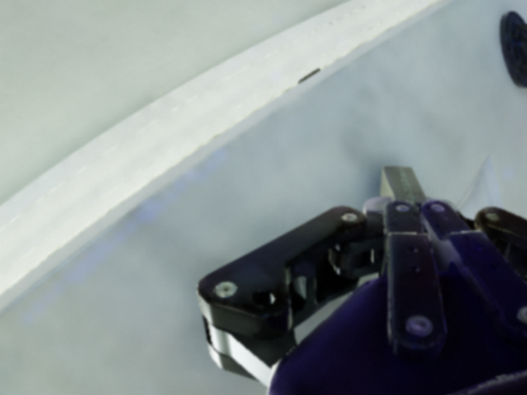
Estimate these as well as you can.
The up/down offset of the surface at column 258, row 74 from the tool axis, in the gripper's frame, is 0.008m up.
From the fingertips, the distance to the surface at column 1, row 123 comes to 0.378m.
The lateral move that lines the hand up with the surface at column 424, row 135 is 0.020m right.
